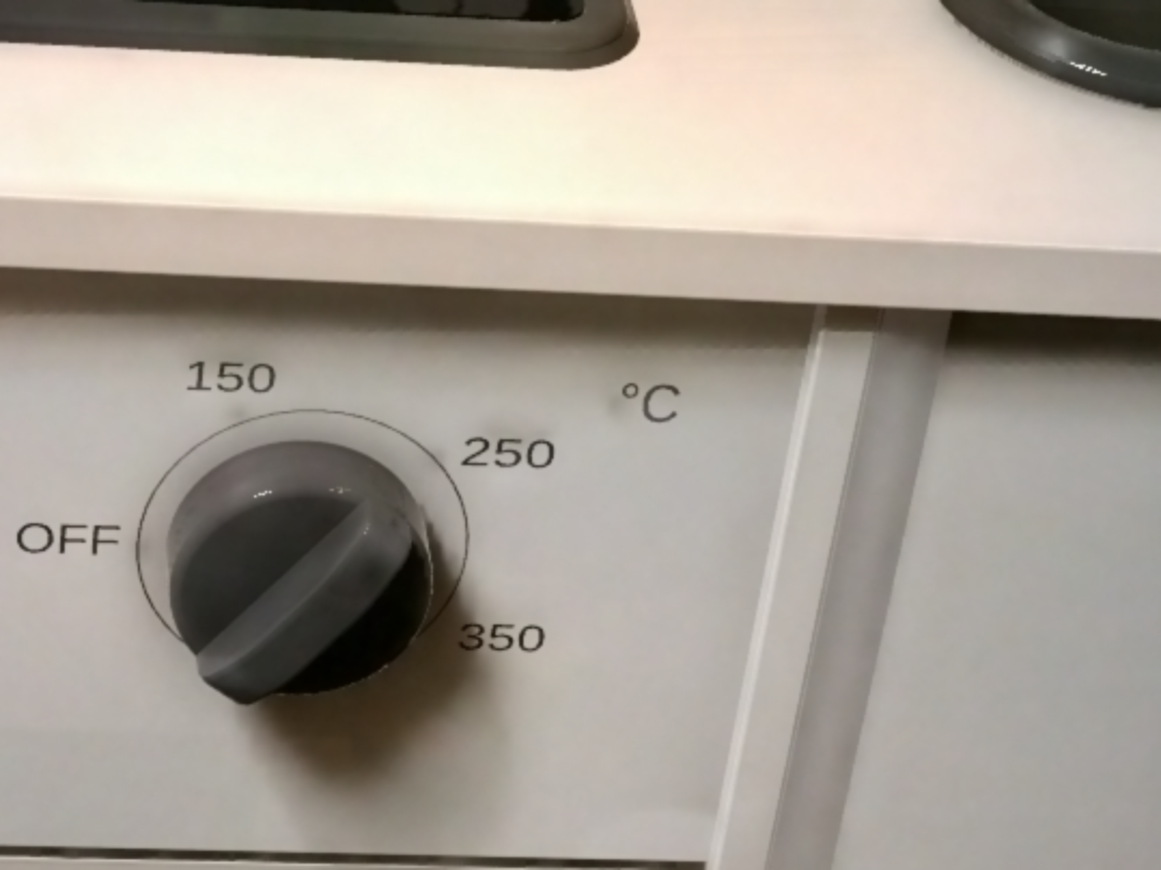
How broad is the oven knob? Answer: 3.9 centimetres
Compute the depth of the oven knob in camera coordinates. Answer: Somewhere near 63.9 centimetres.
